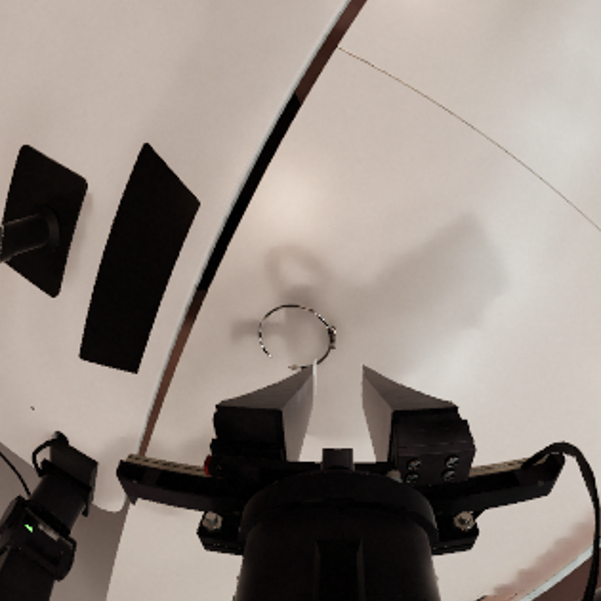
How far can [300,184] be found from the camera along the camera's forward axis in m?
0.228

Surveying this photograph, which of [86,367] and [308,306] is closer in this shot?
[308,306]

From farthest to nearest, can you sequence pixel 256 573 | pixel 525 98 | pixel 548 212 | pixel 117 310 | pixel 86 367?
pixel 86 367, pixel 117 310, pixel 548 212, pixel 525 98, pixel 256 573

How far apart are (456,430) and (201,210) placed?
8.21 inches

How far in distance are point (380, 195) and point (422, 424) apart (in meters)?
0.156

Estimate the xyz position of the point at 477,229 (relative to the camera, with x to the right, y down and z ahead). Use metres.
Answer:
(0.124, -0.048, 0.229)

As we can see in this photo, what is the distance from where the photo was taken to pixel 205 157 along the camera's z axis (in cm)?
22.9

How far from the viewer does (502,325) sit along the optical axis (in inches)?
9.89

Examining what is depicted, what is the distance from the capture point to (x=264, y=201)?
23.4 centimetres

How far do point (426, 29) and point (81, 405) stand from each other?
44.1 cm

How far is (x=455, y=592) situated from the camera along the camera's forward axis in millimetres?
406

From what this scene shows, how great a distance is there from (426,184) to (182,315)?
20.4cm

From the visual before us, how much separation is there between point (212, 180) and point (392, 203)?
12.3 cm

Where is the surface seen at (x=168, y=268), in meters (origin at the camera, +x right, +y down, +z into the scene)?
(-0.098, -0.022, 0.257)

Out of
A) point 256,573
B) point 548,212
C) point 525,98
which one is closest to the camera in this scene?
point 256,573

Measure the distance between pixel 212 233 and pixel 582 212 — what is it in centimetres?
28.5

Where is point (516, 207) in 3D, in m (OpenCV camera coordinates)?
(0.154, -0.064, 0.220)

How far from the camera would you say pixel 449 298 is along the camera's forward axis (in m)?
0.247

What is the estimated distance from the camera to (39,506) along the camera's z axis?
279 mm

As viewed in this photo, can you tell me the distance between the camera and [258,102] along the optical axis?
0.215 metres

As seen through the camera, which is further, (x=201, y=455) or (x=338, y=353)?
(x=201, y=455)

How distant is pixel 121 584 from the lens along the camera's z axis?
46.7 cm

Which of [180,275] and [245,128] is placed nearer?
[245,128]
